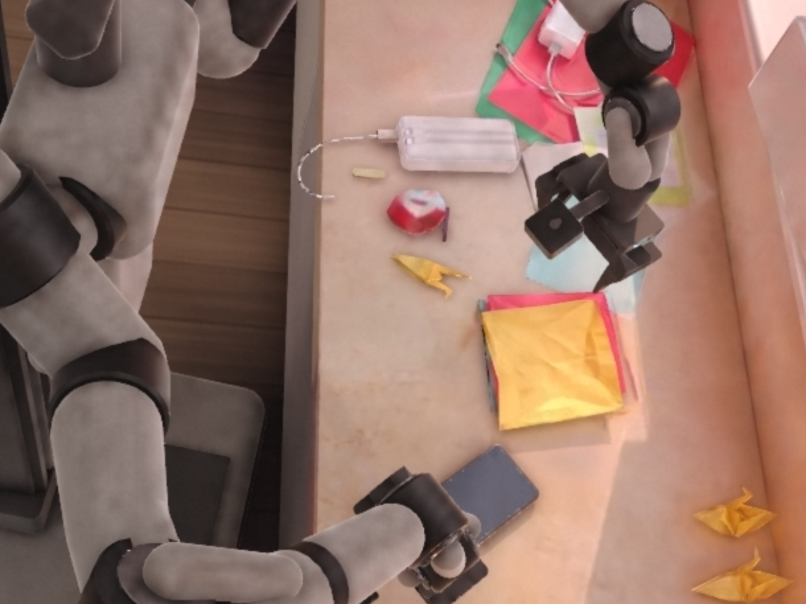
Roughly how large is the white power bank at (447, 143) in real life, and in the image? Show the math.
Actual size ≈ 15.4 cm
Opposite edges: (397, 142), (517, 145)
Size in the image = √((517 − 397)² + (145 − 142)²) = 120 px
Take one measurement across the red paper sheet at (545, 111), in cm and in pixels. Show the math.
Actual size ≈ 12.6 cm
Opposite edges: (498, 81), (578, 132)
Size in the image = √((578 − 498)² + (132 − 81)²) = 95 px
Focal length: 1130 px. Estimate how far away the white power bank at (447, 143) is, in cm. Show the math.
Depth = focal length × actual size / size in the image = 1130 × 15.4 / 120 = 145.0 cm
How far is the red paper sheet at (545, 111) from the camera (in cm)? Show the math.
Depth = focal length × actual size / size in the image = 1130 × 12.6 / 95 = 149.9 cm
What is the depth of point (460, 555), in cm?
92.7
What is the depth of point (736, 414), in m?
1.377
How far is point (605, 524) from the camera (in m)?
1.269
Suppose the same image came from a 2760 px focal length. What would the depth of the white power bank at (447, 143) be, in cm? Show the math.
Depth = focal length × actual size / size in the image = 2760 × 15.4 / 120 = 354.2 cm
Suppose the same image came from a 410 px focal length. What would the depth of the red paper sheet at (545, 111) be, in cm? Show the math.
Depth = focal length × actual size / size in the image = 410 × 12.6 / 95 = 54.4 cm
